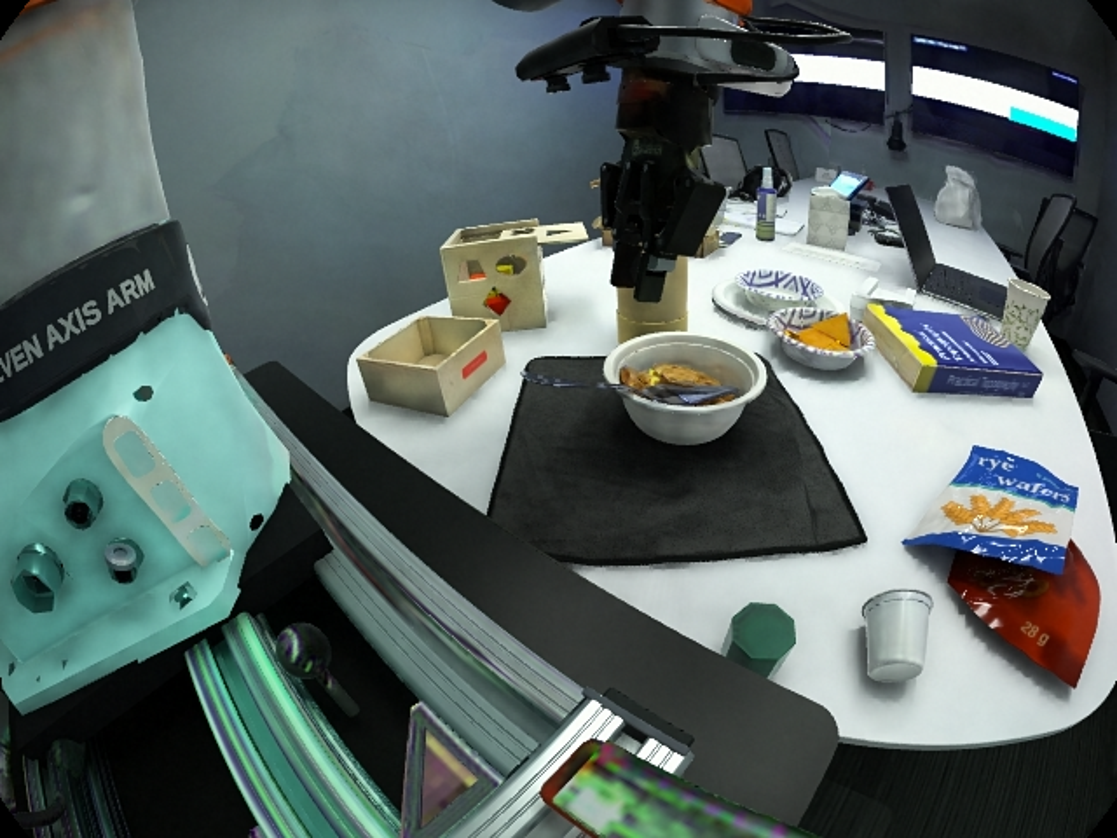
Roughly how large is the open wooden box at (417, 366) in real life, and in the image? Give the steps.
Actual size ~ 17.9 cm
Opposite edges: (358, 366), (500, 366)
Apparent size = 500 - 358 = 142 px
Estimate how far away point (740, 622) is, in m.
0.23
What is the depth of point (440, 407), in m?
0.50
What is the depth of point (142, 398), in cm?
20.6
